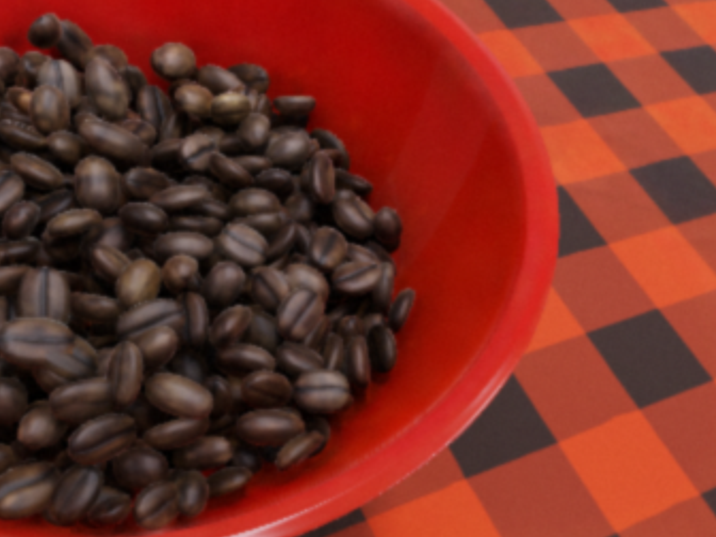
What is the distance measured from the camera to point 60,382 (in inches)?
6.54

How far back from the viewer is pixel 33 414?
0.163 meters

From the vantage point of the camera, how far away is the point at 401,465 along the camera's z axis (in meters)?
0.127

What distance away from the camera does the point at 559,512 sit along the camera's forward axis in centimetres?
30.3

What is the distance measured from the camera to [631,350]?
36.0 centimetres

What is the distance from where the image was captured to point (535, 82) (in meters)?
0.483

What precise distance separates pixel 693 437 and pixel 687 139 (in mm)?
194

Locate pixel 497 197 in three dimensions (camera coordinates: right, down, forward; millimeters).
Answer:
(29, -14, 181)

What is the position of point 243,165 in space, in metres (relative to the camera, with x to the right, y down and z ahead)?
(-0.024, -0.022, 0.202)

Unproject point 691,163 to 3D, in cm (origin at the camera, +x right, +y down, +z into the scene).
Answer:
(17.1, -5.4, 45.3)

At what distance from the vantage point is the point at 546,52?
50.4 centimetres

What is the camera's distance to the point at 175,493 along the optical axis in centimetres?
16.3

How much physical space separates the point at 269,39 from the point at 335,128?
0.085 feet

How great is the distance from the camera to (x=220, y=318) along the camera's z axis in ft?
0.570
